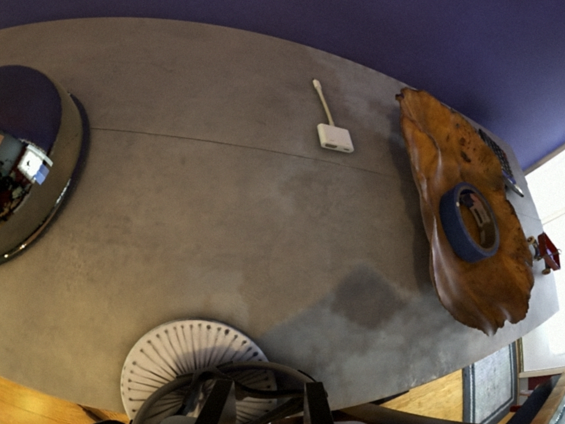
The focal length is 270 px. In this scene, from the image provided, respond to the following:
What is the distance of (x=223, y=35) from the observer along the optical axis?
0.30 meters

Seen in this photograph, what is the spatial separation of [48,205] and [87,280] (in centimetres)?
6.6

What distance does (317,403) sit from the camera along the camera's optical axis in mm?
75

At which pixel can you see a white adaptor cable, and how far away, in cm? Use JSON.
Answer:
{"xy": [335, 140], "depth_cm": 26.1}

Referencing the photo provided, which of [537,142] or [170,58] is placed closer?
[170,58]

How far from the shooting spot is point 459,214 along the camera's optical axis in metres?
0.24

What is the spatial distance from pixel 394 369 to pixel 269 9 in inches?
17.96

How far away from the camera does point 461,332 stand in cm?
22.8

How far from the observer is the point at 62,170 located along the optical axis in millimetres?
155

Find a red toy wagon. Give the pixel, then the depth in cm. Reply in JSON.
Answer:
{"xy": [544, 246], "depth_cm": 31.6}

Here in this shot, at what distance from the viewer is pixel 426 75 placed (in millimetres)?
410

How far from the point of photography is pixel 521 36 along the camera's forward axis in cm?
27.8

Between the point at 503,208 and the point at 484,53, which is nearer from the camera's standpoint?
the point at 503,208

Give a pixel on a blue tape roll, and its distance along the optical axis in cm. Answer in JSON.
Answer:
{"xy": [461, 247], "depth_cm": 24.0}

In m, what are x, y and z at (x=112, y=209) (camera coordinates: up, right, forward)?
(0.002, -0.128, 0.175)

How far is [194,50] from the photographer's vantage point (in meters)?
0.27

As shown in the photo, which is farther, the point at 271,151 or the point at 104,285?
the point at 271,151

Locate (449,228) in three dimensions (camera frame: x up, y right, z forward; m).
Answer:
(-0.018, 0.178, 0.248)

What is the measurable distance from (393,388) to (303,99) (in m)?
0.31

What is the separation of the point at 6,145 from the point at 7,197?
3.4 centimetres

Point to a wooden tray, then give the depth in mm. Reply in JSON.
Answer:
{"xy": [430, 122], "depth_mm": 315}
